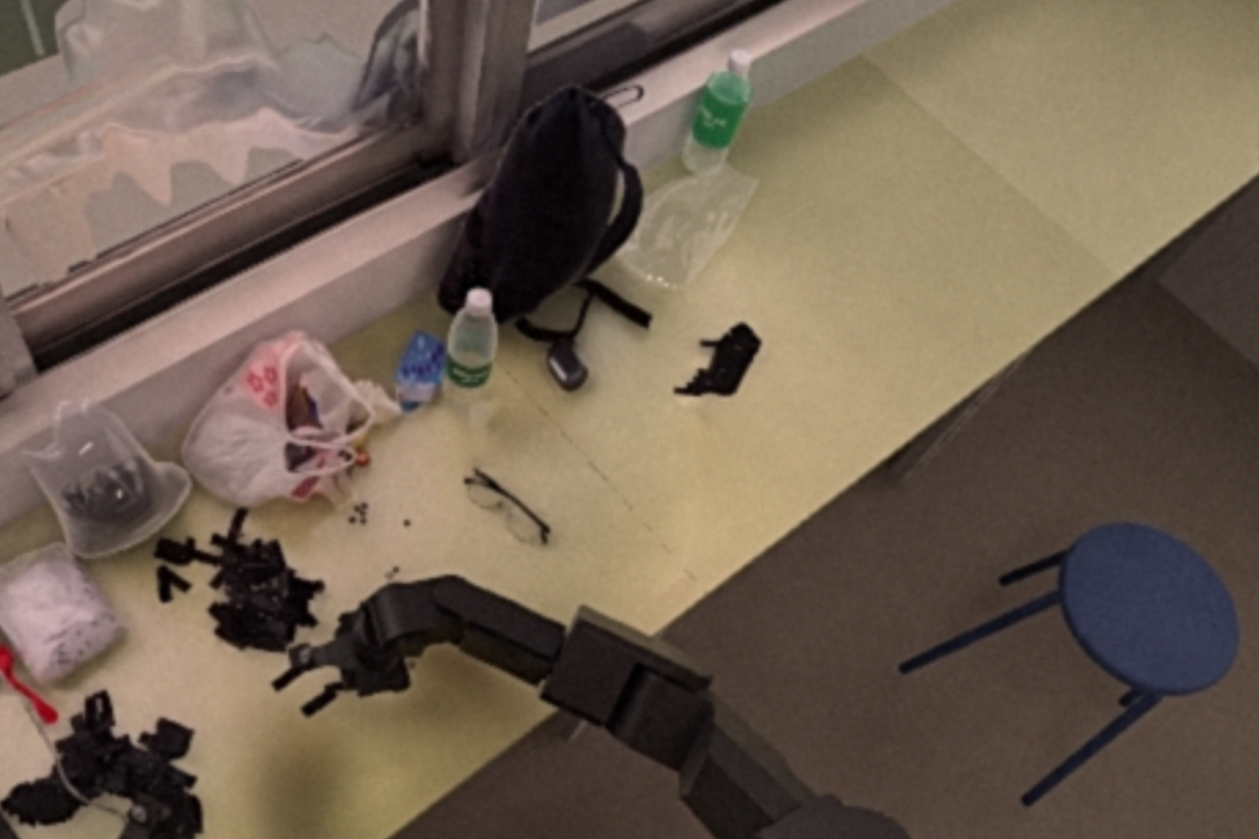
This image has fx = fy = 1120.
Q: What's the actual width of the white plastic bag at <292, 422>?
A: Probably around 0.23 meters.
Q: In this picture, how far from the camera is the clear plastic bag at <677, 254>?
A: Roughly 1.76 meters.
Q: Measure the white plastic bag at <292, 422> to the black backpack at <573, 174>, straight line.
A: The distance is about 0.50 meters.
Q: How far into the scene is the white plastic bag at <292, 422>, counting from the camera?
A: It's roughly 1.50 meters from the lens.
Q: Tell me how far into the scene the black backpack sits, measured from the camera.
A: Estimated at 1.49 meters.
